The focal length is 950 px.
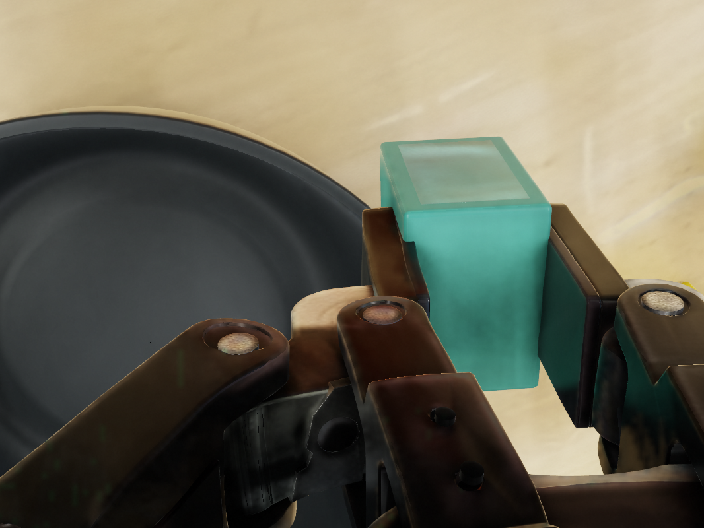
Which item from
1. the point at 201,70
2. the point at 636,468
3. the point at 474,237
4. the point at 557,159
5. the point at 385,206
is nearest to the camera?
the point at 636,468

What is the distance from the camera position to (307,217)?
27.3cm

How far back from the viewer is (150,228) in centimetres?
27.1

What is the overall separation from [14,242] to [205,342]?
178 millimetres

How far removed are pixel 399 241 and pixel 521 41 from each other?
137 mm

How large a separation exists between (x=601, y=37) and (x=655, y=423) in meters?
0.18

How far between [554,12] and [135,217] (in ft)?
0.42

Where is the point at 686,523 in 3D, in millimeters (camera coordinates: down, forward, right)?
(24, 86, 31)

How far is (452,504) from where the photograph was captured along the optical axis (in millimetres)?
81

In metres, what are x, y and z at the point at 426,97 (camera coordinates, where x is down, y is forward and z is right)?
(-0.047, 0.267, 0.021)

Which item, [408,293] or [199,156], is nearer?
[408,293]

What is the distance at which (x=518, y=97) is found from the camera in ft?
0.89

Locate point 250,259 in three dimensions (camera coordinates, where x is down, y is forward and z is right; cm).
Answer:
(-0.1, 27.8, -3.0)

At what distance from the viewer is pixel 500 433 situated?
89 mm

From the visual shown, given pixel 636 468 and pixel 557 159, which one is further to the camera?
pixel 557 159

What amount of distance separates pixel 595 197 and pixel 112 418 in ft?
0.71

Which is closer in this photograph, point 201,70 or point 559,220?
point 559,220

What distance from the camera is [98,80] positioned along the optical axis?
25.5 cm

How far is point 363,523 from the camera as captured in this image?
11.6 cm

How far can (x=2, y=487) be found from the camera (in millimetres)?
89

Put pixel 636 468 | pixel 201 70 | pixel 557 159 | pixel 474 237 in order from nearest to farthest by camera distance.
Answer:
pixel 636 468
pixel 474 237
pixel 201 70
pixel 557 159

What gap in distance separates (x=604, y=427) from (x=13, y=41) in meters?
0.19

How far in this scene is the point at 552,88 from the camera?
270 mm
